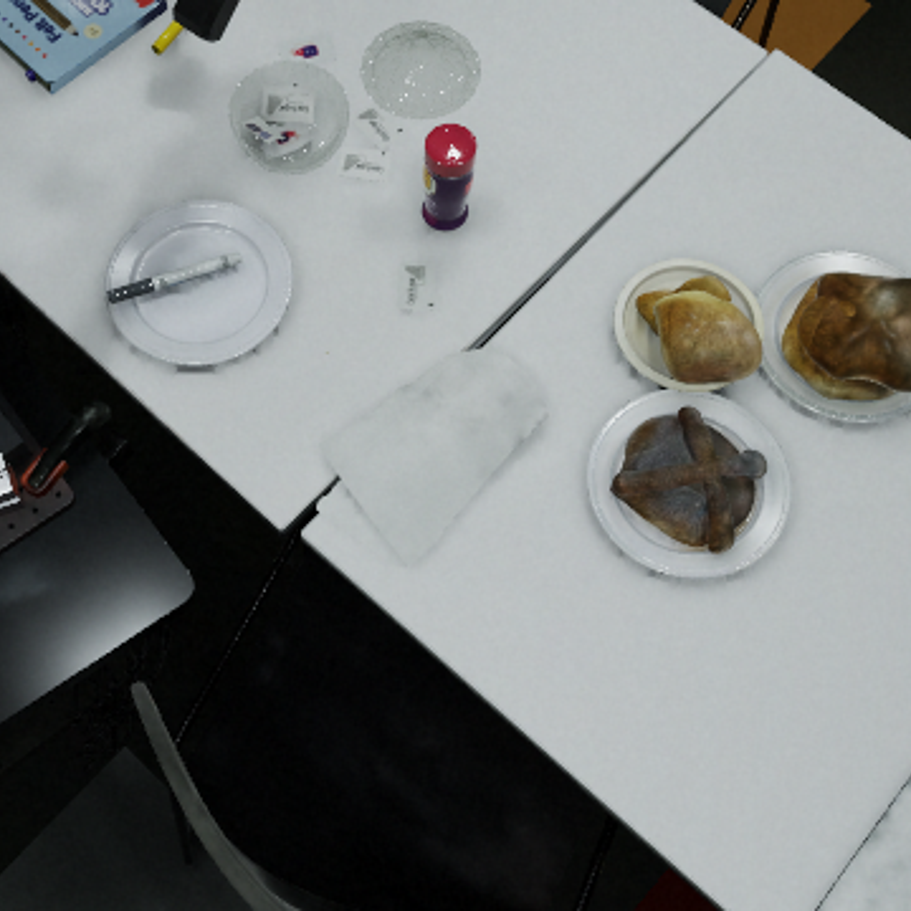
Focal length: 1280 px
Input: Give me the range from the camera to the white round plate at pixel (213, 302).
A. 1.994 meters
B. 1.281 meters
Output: B.
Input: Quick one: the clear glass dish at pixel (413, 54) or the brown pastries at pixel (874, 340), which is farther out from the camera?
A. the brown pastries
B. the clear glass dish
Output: B.
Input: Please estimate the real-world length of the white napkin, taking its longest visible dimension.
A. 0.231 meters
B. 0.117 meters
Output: A.
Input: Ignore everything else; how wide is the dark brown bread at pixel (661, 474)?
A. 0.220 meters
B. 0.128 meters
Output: B.
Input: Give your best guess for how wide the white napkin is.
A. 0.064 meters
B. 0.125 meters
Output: B.
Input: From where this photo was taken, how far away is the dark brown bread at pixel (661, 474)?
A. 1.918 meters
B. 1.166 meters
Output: B.
